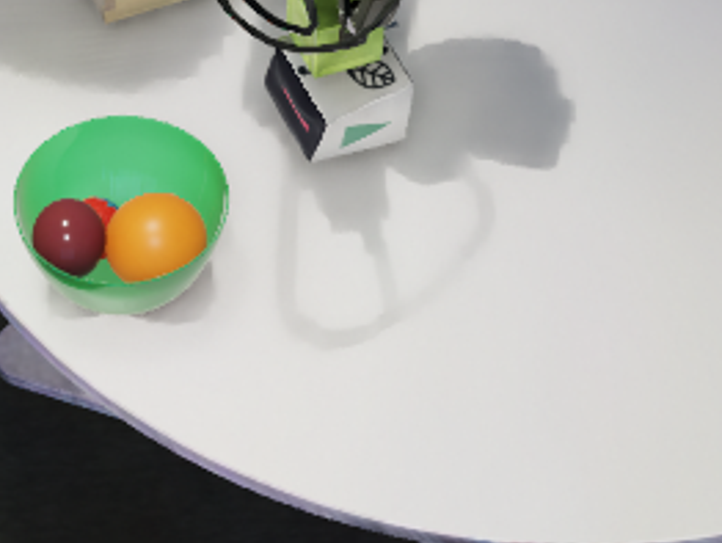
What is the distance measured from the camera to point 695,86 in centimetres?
194.3

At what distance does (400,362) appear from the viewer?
1771mm

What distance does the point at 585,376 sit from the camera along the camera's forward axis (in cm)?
177.3

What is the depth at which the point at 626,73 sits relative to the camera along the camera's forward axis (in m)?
1.947

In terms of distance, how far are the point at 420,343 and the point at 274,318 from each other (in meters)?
0.106

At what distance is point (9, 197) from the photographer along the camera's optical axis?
1838mm

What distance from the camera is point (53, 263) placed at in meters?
1.730

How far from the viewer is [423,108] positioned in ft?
6.276

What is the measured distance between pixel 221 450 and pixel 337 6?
1.077ft

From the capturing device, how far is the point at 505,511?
1.703 metres

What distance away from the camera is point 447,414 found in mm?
1747

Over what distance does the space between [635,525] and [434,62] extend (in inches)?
17.00

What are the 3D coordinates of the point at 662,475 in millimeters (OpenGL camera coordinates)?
(208, -140, -1728)

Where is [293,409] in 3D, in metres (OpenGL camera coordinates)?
(-0.047, -0.096, -1.742)

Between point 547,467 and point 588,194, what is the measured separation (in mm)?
246

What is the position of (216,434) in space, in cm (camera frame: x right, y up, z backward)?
(-10.0, -11.3, -172.5)
